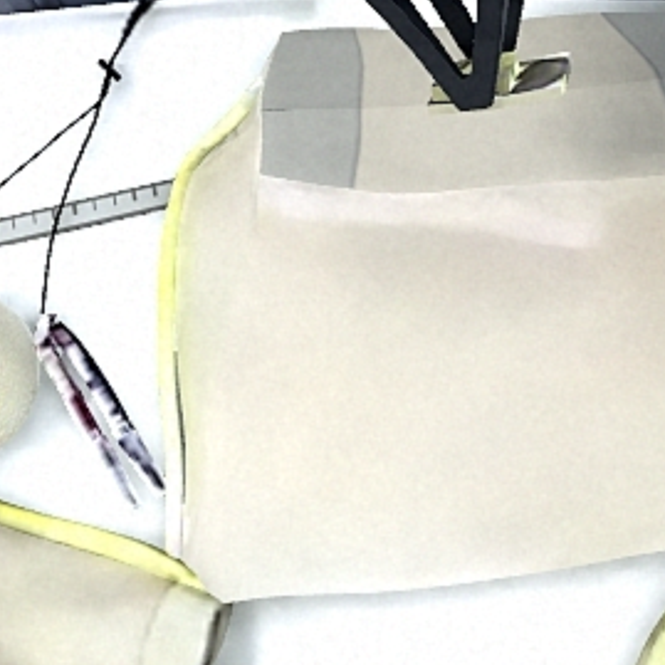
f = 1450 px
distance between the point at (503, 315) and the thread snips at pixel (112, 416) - 20.6 centimeters.
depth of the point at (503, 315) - 70.4 centimeters.
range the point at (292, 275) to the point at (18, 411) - 15.8 centimeters.
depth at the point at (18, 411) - 74.8 centimeters.
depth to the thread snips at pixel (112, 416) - 75.1 centimeters.
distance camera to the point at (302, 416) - 71.3 centimeters.
